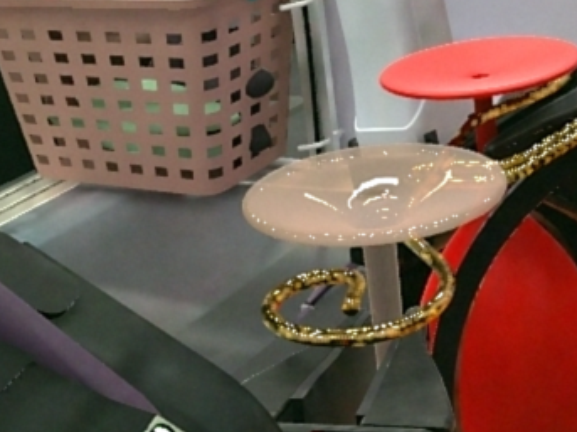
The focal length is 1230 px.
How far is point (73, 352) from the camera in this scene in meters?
0.172

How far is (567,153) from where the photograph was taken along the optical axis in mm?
381

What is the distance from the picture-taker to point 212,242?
1049 mm

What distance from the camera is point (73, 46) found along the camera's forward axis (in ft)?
3.780

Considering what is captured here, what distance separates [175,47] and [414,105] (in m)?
0.419

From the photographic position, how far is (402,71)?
0.471 meters

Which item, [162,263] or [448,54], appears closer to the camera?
[448,54]

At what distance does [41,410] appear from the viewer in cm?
16.4

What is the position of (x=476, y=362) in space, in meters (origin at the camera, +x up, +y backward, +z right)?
(-0.056, -0.469, 0.072)

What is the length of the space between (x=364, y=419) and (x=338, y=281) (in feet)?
0.190

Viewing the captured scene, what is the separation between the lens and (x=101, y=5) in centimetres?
110.0

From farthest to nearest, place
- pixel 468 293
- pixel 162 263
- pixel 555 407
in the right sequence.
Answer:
pixel 162 263 → pixel 555 407 → pixel 468 293

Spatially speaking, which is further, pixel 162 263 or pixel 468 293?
pixel 162 263

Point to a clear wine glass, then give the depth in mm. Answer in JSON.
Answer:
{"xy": [412, 182], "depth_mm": 335}

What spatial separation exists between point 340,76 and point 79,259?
0.981ft

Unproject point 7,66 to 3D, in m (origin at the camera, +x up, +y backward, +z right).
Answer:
(0.145, -1.213, -0.272)

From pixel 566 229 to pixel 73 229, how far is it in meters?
0.670

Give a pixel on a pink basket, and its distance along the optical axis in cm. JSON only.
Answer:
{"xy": [195, 172], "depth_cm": 114.5}

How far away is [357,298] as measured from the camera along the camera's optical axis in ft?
1.026
